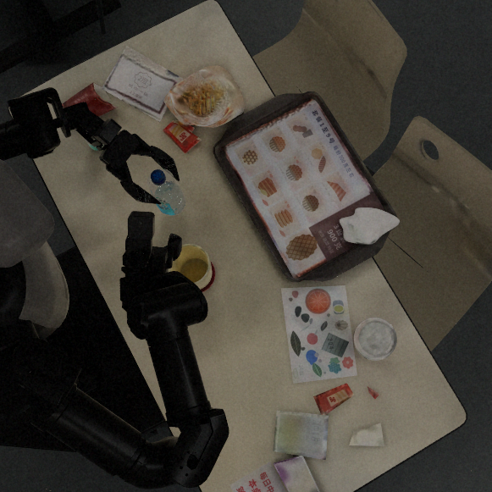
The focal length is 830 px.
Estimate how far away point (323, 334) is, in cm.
187.2
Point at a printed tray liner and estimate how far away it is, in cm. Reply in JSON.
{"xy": [303, 197], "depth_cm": 194.6}
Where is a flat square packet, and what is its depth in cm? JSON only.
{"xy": [295, 439], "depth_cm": 181.9}
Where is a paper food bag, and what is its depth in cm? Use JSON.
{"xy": [178, 101], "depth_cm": 197.9}
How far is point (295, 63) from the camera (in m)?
2.38
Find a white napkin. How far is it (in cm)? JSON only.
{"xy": [356, 225], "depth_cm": 188.9}
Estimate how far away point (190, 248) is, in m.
1.86
